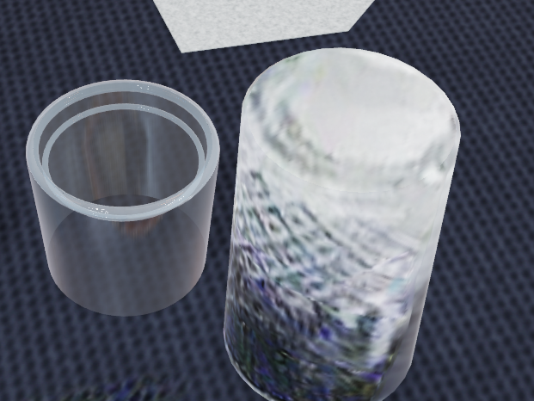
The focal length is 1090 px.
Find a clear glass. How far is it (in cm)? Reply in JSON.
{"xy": [112, 144], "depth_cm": 49.3}
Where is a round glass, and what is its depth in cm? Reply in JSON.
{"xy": [365, 237], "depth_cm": 40.4}
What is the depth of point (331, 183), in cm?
39.1
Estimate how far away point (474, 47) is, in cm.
67.2
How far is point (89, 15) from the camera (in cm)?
67.7
